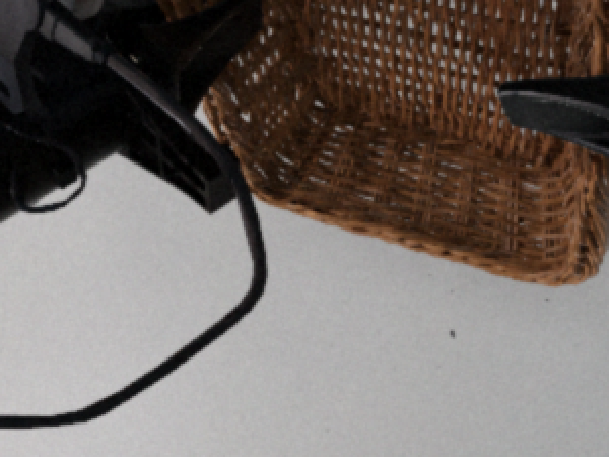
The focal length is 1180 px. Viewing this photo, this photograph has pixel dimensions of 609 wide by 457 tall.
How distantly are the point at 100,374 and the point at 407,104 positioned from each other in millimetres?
335

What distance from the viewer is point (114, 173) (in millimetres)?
871

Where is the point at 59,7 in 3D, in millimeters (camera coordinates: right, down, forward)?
(-88, -79, 415)

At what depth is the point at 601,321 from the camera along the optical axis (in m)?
0.68

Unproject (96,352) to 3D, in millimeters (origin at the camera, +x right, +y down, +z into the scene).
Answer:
(-148, 88, 834)

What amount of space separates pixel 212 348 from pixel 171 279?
0.06 meters

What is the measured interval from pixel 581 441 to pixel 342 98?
0.23m

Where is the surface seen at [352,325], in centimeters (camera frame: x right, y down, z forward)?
(3.0, 6.1, 74.8)

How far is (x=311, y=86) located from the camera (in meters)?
0.63

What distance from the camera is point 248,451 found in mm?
757

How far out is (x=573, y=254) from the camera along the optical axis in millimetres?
567

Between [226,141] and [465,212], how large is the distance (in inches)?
5.13

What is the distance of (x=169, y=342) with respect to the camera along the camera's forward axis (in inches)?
31.81

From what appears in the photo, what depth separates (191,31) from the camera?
0.50 metres

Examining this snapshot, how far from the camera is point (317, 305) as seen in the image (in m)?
0.76

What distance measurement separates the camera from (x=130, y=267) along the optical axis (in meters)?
0.84
